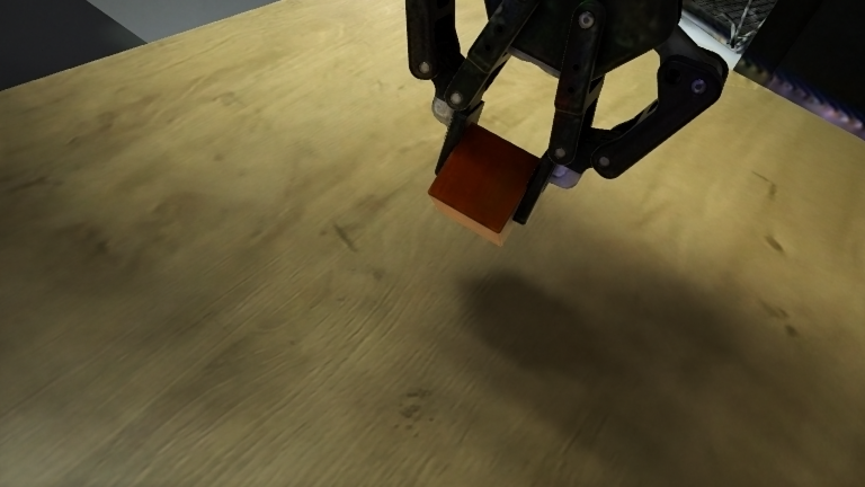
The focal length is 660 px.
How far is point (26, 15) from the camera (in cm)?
57.3
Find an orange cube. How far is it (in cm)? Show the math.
Pixel: (465, 189)
Edges: (461, 224), (509, 141)
Span in the image = sqrt((509 - 461)**2 + (224 - 141)**2) = 96 px
Physical span ~ 4.7 cm
Depth = focal length * physical span / span in the image = 660 * 4.7 / 96 = 32.3 cm
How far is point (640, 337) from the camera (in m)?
0.37
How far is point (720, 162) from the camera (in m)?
0.52
